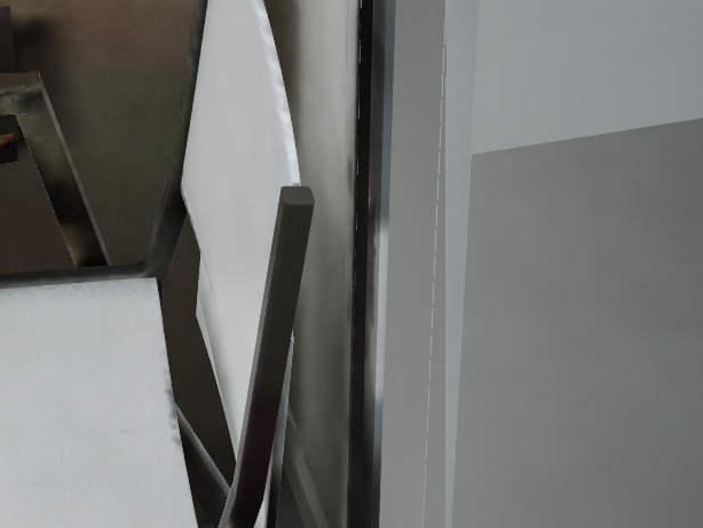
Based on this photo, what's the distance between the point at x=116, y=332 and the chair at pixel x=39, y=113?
Around 0.21 meters.
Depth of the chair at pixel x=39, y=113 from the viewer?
Around 2.33 meters.
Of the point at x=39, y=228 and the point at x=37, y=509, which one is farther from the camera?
The point at x=39, y=228.
